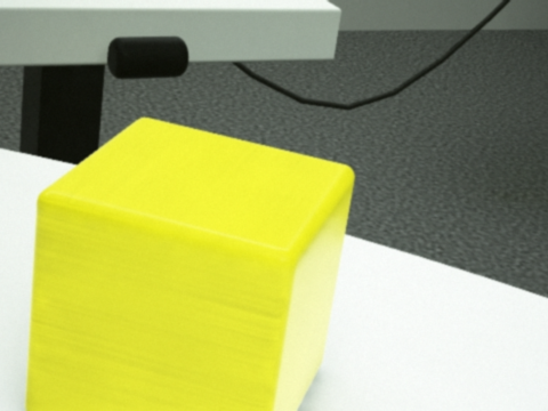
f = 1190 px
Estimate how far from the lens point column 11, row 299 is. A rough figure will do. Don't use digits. Twenty-seven centimetres.
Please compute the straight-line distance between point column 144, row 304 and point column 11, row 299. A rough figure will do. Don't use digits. Seven centimetres.
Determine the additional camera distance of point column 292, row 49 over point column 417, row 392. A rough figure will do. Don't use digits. Twenty-nine centimetres.
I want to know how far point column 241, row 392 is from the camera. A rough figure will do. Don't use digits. Twenty-two centimetres.
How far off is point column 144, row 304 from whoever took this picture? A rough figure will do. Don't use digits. Twenty-one centimetres.
